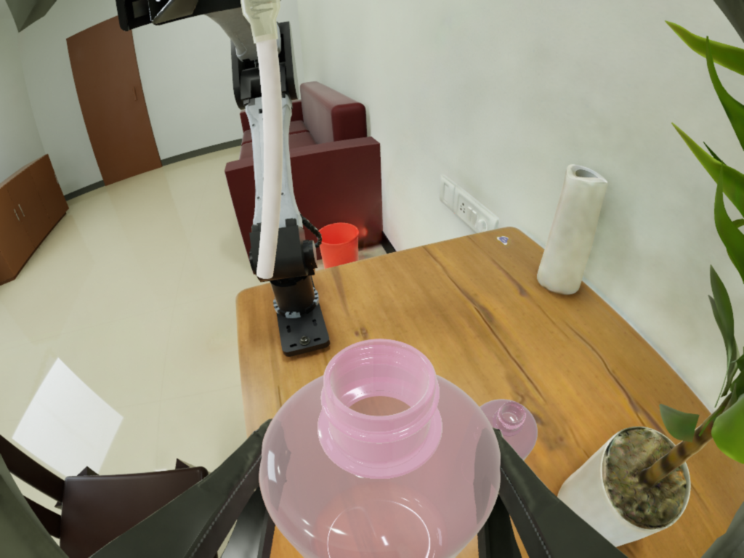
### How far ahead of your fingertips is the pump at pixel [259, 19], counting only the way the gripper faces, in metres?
0.044 m in the pointing direction.

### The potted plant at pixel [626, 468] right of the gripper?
Yes

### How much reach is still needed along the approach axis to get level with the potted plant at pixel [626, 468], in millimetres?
57 mm or so.

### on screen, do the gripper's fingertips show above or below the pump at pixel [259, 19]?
In the picture, the gripper's fingertips are below the pump at pixel [259, 19].

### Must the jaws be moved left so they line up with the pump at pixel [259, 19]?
Yes

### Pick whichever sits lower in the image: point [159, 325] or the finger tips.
The finger tips are lower in the image.

